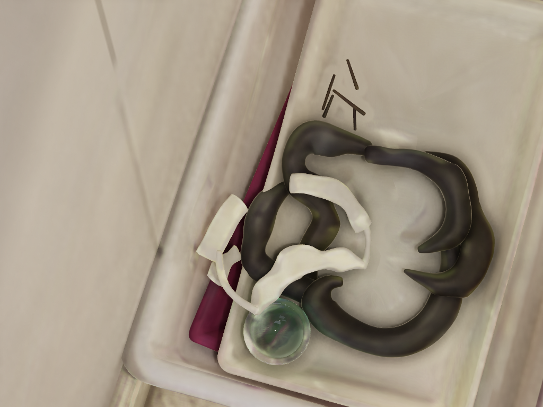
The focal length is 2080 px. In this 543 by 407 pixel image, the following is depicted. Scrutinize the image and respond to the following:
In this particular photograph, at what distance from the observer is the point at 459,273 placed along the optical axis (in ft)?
3.539

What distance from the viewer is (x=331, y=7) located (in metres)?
1.108

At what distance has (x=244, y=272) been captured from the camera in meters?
1.087

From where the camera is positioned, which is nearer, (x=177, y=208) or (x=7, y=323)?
(x=7, y=323)

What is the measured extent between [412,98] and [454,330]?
0.126 meters

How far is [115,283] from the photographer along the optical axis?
959 mm

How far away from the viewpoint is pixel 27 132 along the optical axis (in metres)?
0.692

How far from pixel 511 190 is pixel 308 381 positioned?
14.6cm

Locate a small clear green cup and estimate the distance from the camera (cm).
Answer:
(266, 343), 108.9 cm

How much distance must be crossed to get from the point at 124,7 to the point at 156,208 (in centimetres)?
23.5

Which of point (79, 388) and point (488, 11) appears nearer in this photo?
point (79, 388)

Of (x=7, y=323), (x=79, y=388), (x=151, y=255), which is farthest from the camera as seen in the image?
(x=151, y=255)

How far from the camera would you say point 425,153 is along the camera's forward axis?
1082 mm

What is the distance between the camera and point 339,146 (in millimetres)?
1091

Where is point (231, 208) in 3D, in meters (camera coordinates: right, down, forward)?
(-0.021, 0.002, 1.072)

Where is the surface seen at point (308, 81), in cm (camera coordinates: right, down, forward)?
(2.0, -6.5, 110.2)

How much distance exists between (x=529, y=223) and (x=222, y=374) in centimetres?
18.6

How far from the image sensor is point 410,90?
1106 millimetres
